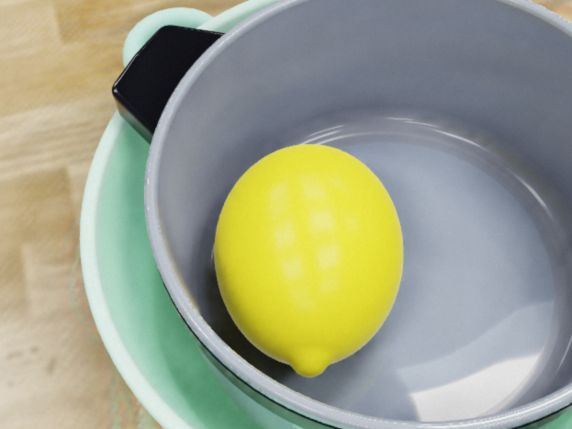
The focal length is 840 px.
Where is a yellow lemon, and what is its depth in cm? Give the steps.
Position in the image: (276, 276)
Opposite edges: (254, 164), (364, 345)
Span in pixels = √((364 - 254)² + (345 - 164)²) = 212 px
True span ≈ 5.4 cm
Distance from the camera = focal length · true span / span in pixels = 840 · 5.4 / 212 = 21.4 cm
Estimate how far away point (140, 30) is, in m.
0.250
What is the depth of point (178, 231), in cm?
22.2
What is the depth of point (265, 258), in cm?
20.1
